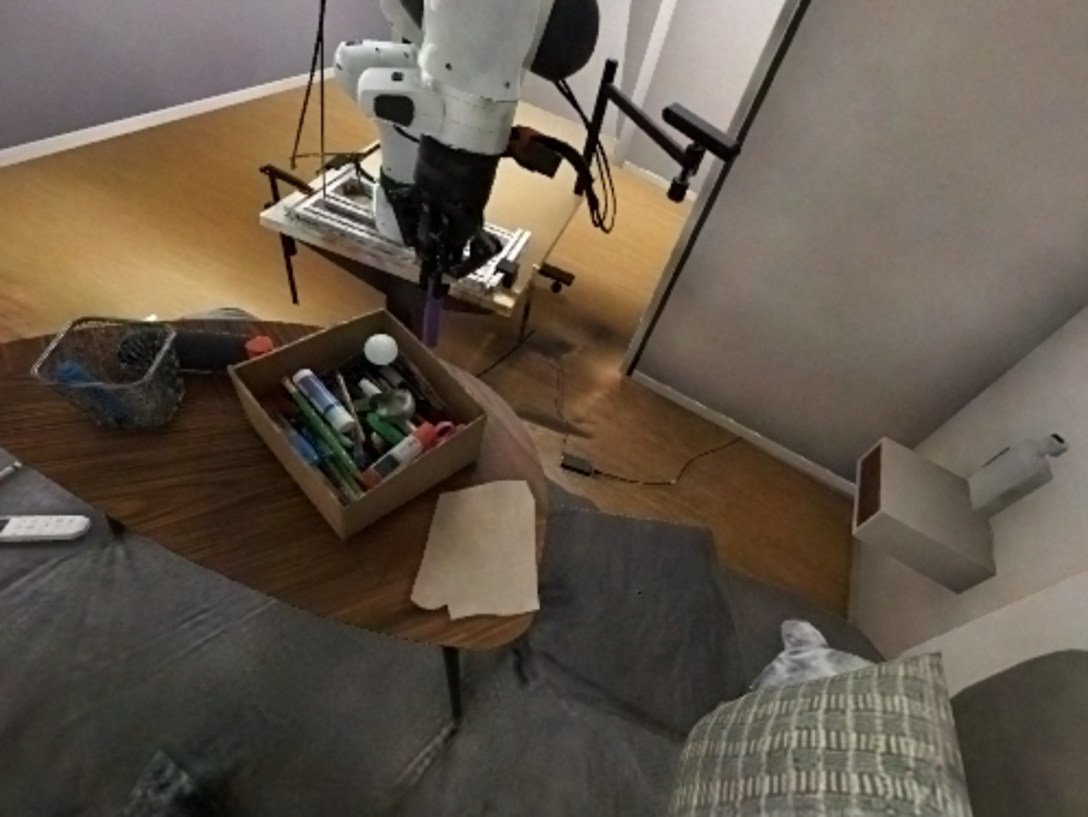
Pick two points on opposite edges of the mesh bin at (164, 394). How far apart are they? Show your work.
Physical span ≈ 13.1 cm
Edge pixels: (105, 427), (111, 317)
Apparent span = √((111 − 105)² + (427 − 317)²) = 110 px
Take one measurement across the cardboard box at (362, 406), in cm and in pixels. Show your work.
Physical span ≈ 25.1 cm
Edge pixels: (317, 332), (416, 495)
Apparent span = √((416 − 317)² + (495 − 332)²) = 191 px
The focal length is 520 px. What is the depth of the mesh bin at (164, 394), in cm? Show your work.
Distance from the camera = focal length × physical span / apparent span = 520 × 13.1 / 110 = 61.9 cm
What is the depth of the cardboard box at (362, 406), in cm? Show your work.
Distance from the camera = focal length × physical span / apparent span = 520 × 25.1 / 191 = 68.3 cm
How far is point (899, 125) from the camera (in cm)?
141.0
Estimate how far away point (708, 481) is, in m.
2.043
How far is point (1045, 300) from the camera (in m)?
1.532
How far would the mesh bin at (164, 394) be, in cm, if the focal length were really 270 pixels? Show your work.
Distance from the camera = focal length × physical span / apparent span = 270 × 13.1 / 110 = 32.2 cm
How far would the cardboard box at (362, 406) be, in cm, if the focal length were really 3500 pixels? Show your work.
Distance from the camera = focal length × physical span / apparent span = 3500 × 25.1 / 191 = 459.9 cm
